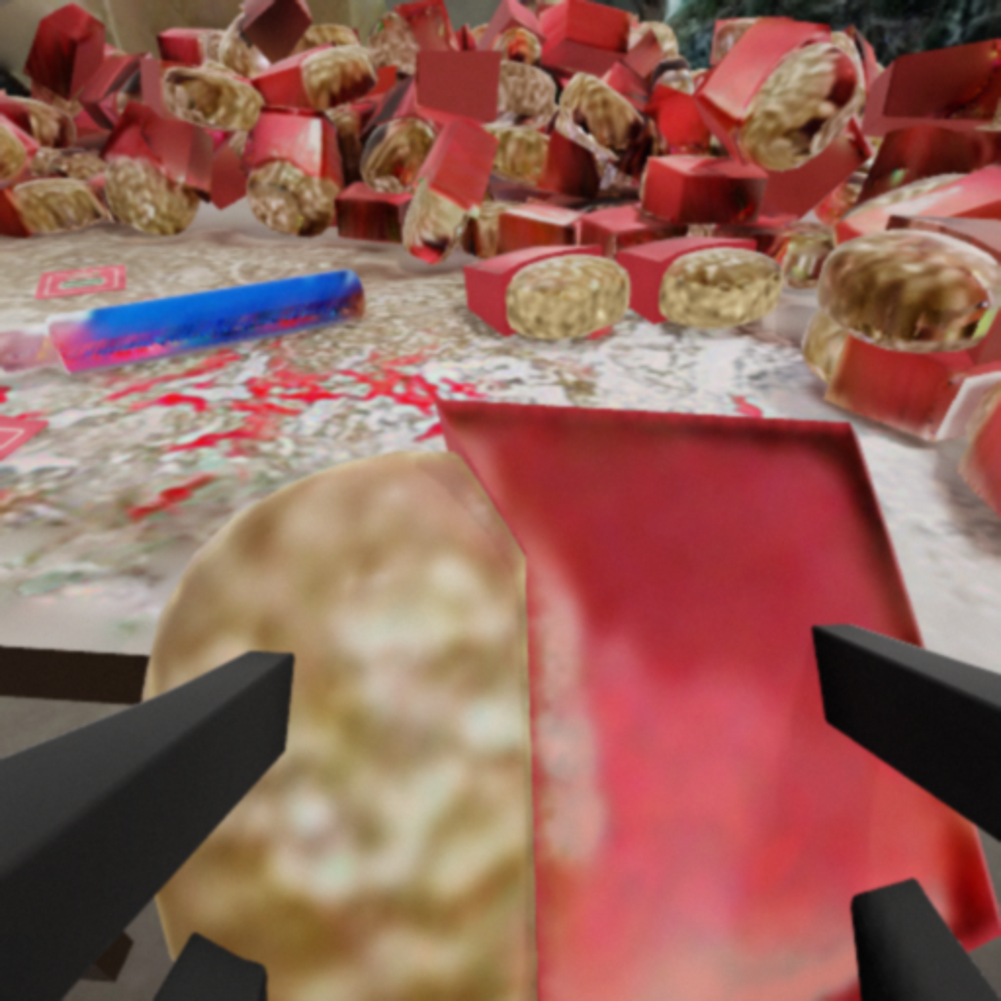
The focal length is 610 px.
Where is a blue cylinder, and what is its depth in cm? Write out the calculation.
Pixel: (204, 311)
Opposite edges: (177, 295), (186, 353)
Span in the image = √((186 − 177)² + (353 − 295)²) = 59 px
Actual span ≈ 2.8 cm
Distance from the camera = focal length × actual span ÷ span in the image = 610 × 2.8 ÷ 59 = 28.9 cm
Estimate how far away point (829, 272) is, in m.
0.258
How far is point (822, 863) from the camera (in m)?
0.062
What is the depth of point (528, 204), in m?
0.441
